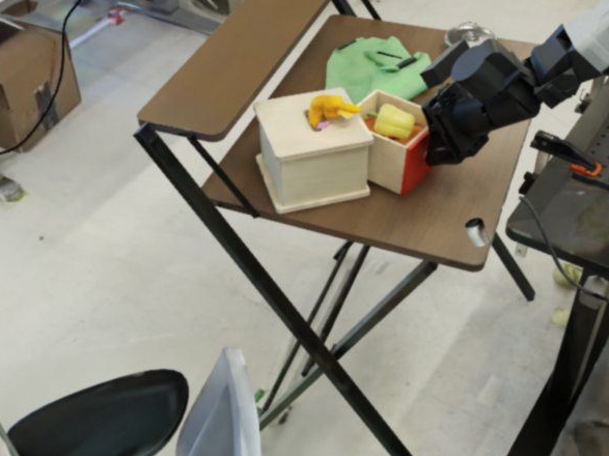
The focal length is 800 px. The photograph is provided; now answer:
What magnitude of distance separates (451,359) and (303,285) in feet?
1.359

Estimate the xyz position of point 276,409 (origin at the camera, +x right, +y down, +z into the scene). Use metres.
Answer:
(-0.056, 0.355, 1.597)

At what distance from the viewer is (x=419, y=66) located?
1.484 meters

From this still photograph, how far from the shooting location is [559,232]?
3.833ft

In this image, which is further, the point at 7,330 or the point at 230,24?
the point at 7,330

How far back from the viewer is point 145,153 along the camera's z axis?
2.501 metres

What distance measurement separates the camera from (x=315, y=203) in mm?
1242

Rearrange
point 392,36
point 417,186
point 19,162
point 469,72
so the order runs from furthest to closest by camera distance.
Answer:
point 19,162 → point 392,36 → point 417,186 → point 469,72

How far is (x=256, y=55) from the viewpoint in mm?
1334

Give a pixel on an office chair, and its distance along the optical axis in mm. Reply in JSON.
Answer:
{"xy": [107, 414], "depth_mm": 1040}

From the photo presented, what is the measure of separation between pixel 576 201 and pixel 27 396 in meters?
1.291

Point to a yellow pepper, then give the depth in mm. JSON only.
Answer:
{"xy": [390, 118], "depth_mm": 1245}

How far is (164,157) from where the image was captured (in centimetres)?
121.0

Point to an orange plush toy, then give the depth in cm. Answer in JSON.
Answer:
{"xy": [332, 107], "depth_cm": 119.8}

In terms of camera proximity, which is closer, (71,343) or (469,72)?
(469,72)

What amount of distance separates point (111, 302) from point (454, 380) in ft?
2.849

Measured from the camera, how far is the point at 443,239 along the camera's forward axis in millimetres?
1189

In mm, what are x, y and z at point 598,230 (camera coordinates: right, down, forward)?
(413, 2, 1170)

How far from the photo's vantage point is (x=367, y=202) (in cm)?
125.2

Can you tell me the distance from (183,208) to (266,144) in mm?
1085
